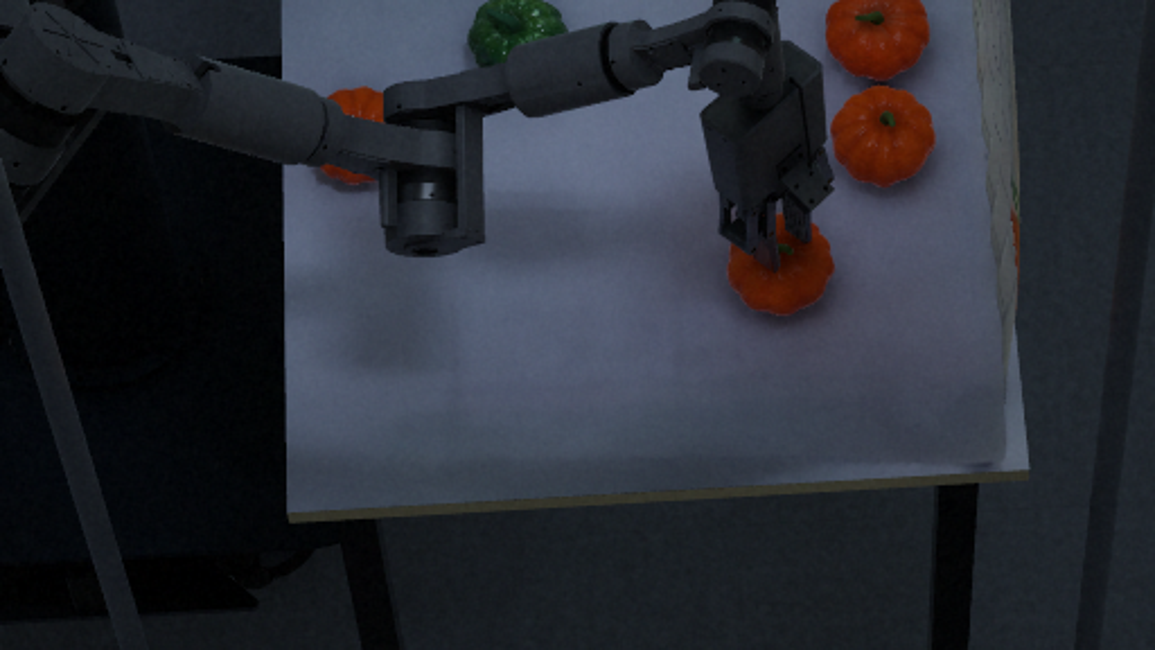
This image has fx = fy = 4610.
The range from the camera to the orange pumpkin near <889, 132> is 3.7 m.
